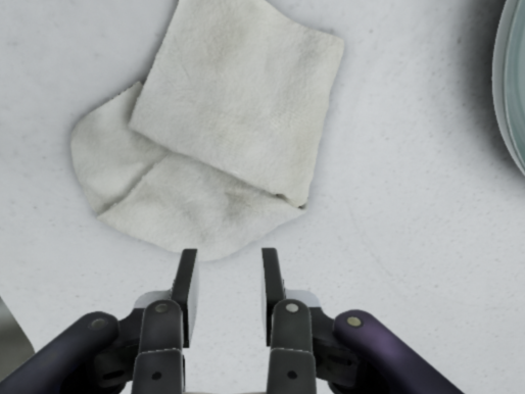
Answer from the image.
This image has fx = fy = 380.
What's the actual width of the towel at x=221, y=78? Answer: 13.5cm or so.
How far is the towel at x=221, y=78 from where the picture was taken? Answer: Maybe 24.4cm.
